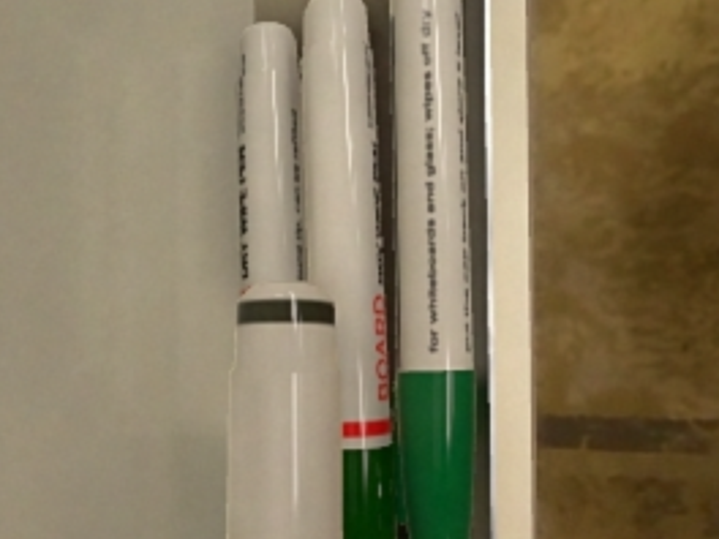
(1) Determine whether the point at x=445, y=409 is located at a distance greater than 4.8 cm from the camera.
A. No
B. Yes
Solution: B
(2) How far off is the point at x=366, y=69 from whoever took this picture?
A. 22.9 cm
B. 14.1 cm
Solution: B
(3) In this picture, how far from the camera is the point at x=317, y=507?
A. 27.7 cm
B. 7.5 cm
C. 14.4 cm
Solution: B
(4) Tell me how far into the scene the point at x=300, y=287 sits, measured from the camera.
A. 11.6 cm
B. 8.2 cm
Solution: B
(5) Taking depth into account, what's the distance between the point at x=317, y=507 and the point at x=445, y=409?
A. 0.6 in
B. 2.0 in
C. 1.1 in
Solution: B
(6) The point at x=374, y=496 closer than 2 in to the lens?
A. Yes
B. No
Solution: B
